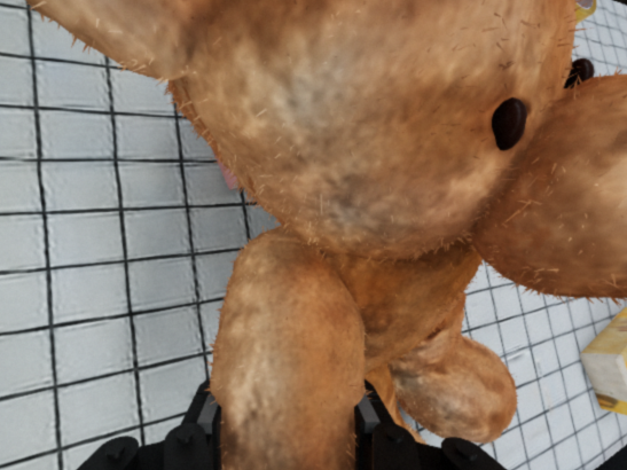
[request] If I'm looking through this camera, how far away is the teddy bear at x=327, y=44?
[reply] 66 millimetres
[request] How far is the point at x=528, y=465 from where the picture was taken?
[reply] 348 millimetres
[request] Is the point at x=435, y=92 less than 50 millimetres away from where the picture was taken? Write 1 for yes and 0 for no.
[reply] 0
[request] Tell me the depth offset from the point at x=117, y=451 to the point at x=543, y=277.
[reply] 22 millimetres
[request] Depth ordering question: the point at x=392, y=37 in front of the point at x=581, y=469 relative to the camera? Write 1 for yes and 0 for no.
[reply] 1
[request] So how far away from us is the point at x=306, y=306 in this picture?
[reply] 109 millimetres
